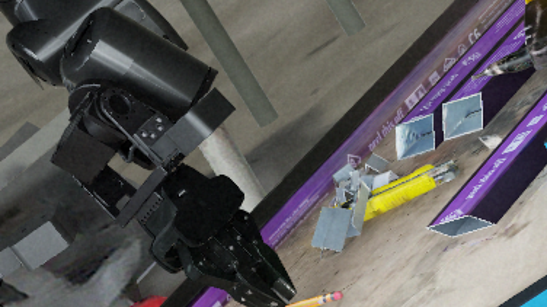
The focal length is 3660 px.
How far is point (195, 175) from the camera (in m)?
3.214
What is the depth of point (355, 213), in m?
3.362
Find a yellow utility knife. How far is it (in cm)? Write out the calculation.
Location: (416, 181)
Endpoints: (366, 206), (456, 164)
Size in the image = sqrt((456 - 366)^2 + (206 - 164)^2) = 99 px
Physical size ≈ 9.4 cm
Depth = focal length * physical size / size in the image = 3660 * 9.4 / 99 = 347.5 cm
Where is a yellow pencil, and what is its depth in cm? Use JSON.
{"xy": [317, 298], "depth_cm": 318.8}
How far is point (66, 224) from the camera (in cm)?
299.9
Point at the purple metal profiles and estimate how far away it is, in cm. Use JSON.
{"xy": [424, 121], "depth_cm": 354.9}
